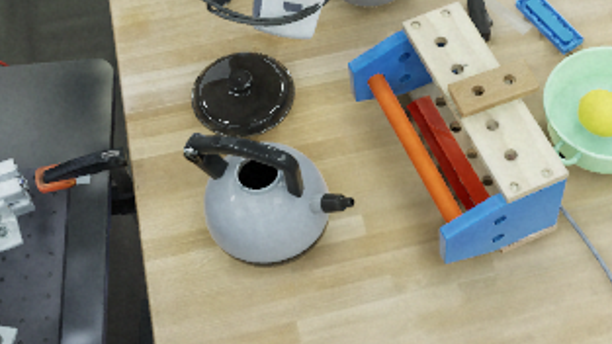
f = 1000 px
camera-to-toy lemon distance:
1130 mm
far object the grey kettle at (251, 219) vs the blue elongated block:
The blue elongated block
